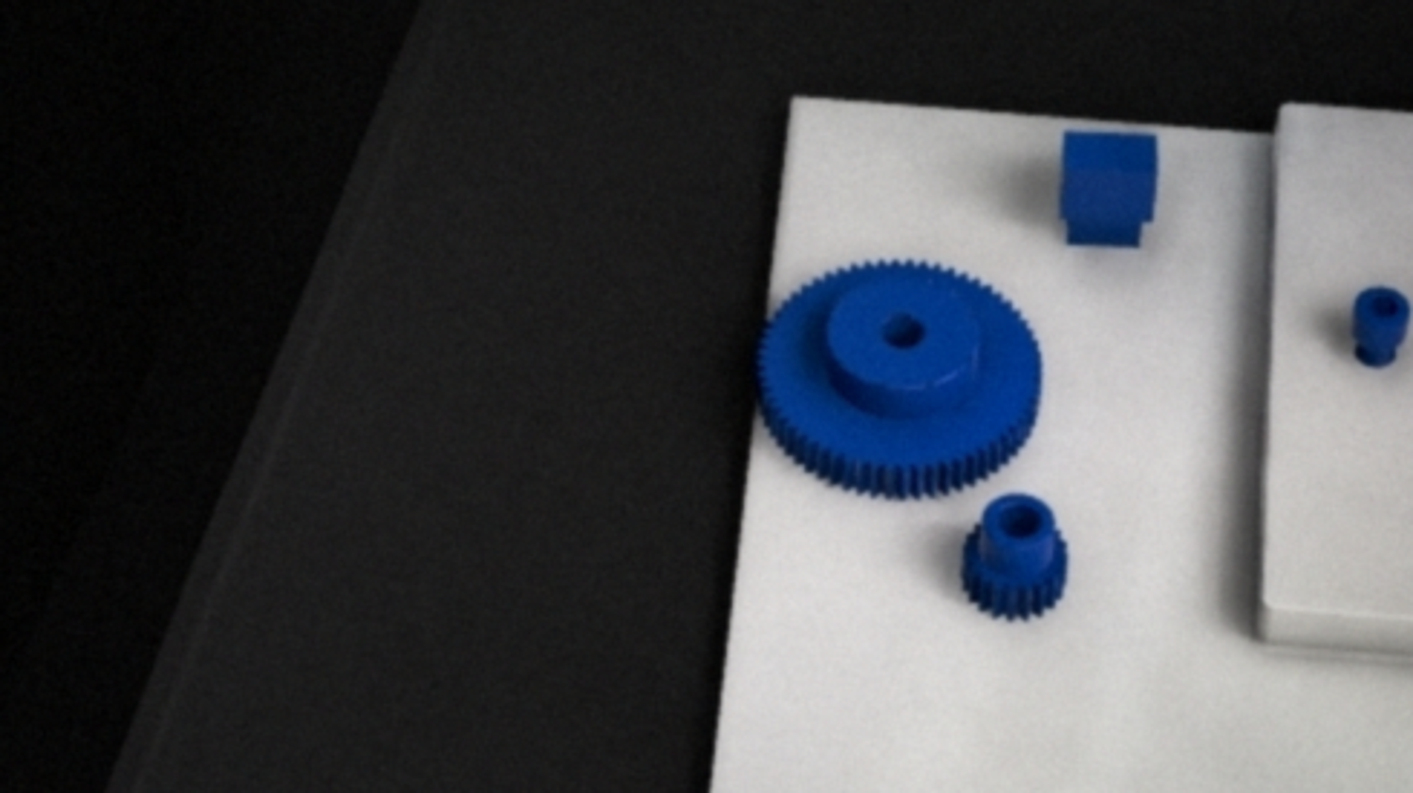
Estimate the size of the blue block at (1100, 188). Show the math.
Actual size ≈ 2.2 cm
Edge pixels: (1058, 187), (1155, 191)
Apparent size = sqrt((1155 - 1058)^2 + (191 - 187)^2) = 97 px
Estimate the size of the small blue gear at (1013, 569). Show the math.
Actual size ≈ 2.7 cm
Edge pixels: (1013, 493), (1013, 619)
Apparent size = 619 - 493 = 126 px
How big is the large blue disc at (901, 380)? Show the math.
Actual size ≈ 6.2 cm
Edge pixels: (759, 380), (1041, 380)
Apparent size = 1041 - 759 = 282 px
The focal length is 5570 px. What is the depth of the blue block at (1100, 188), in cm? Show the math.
Distance = focal length * actual size / apparent size = 5570 * 2.2 / 97 = 126.3 cm
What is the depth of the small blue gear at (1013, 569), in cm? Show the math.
Distance = focal length * actual size / apparent size = 5570 * 2.7 / 126 = 119.4 cm
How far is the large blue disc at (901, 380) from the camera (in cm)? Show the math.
Distance = focal length * actual size / apparent size = 5570 * 6.2 / 282 = 122.5 cm
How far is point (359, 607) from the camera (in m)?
1.188
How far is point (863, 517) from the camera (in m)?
1.203
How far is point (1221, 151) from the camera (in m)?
1.280
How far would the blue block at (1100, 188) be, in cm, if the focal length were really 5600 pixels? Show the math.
Distance = focal length * actual size / apparent size = 5600 * 2.2 / 97 = 127.0 cm
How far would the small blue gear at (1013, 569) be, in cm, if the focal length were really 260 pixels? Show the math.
Distance = focal length * actual size / apparent size = 260 * 2.7 / 126 = 5.6 cm
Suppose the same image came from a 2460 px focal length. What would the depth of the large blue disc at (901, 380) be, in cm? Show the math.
Distance = focal length * actual size / apparent size = 2460 * 6.2 / 282 = 54.1 cm
